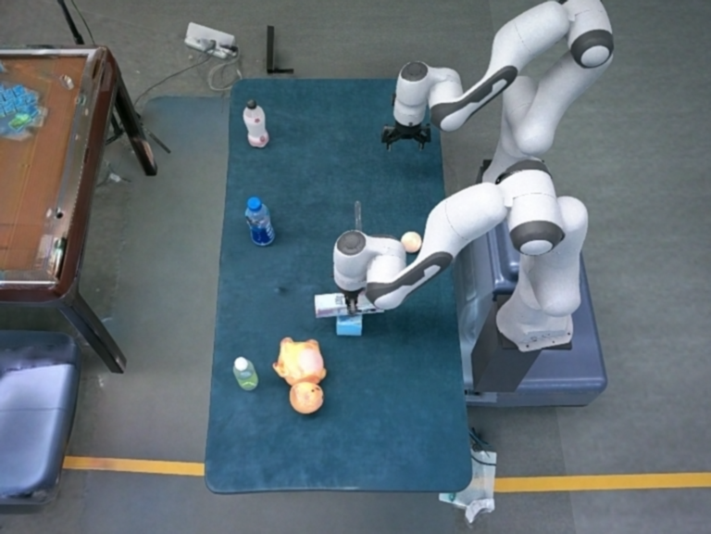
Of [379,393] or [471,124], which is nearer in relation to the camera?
[379,393]

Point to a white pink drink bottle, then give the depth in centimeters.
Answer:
(251, 119), 229.9 centimeters

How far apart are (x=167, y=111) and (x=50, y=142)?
1070 millimetres

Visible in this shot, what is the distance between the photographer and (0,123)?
2478mm

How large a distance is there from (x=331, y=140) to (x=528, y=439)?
133.9 cm

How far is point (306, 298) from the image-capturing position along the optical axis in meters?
2.186

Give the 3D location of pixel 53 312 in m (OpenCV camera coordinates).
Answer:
(-1.231, 0.187, 2.958)

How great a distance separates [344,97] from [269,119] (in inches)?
10.89

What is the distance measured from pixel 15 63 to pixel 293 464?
1.769m

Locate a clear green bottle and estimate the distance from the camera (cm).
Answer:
[245, 375], 194.5 cm

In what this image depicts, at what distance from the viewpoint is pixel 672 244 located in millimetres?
3169

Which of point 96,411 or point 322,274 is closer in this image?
point 322,274

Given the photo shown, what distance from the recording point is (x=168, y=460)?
2.689 meters

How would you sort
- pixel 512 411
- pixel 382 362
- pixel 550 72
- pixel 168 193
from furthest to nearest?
pixel 168 193
pixel 512 411
pixel 382 362
pixel 550 72

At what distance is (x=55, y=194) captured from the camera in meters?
2.348

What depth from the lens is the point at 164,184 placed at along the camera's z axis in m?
3.265

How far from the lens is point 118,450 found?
8.868 ft

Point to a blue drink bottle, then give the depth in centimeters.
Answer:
(258,232), 218.9 centimeters

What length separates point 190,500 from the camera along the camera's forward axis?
2624 mm

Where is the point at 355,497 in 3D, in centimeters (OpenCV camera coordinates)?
(-0.2, 83.6, 264.0)
